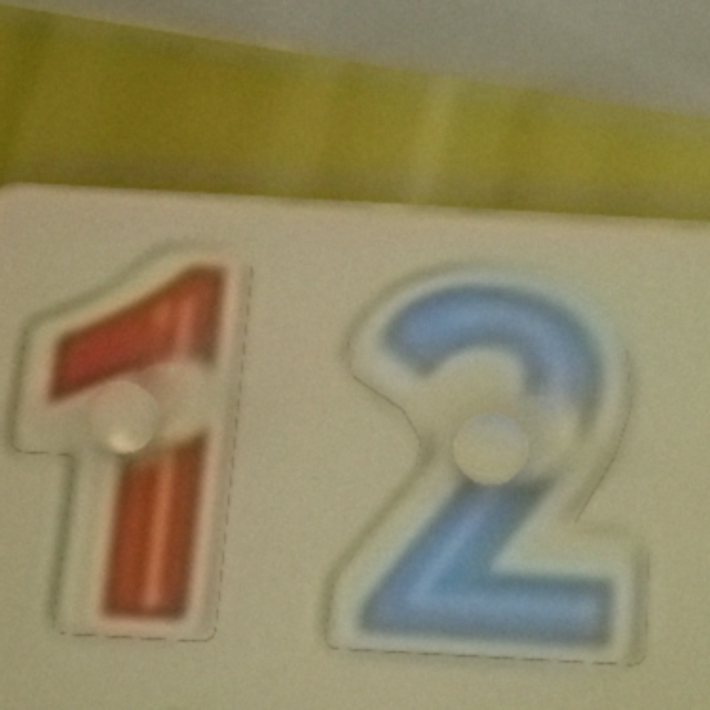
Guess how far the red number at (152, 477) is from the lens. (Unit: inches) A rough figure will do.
19
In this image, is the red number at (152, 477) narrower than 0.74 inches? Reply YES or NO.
NO.
